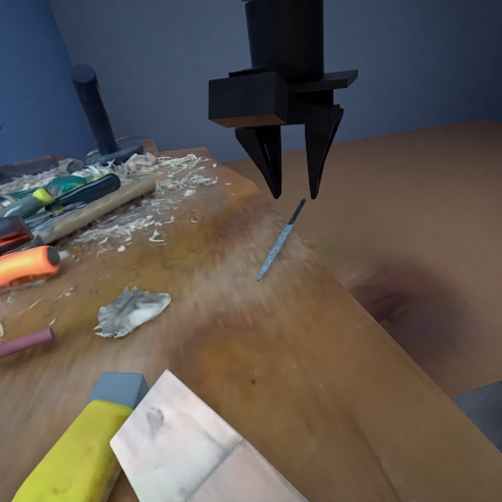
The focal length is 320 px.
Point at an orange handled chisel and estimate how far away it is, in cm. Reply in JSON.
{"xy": [30, 268], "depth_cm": 26.7}
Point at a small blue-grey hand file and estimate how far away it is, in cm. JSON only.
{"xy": [277, 244], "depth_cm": 26.9}
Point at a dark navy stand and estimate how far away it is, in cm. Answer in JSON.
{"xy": [83, 83], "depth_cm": 41.5}
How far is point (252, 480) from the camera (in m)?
0.095
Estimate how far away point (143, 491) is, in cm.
10.1
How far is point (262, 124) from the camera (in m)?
0.198
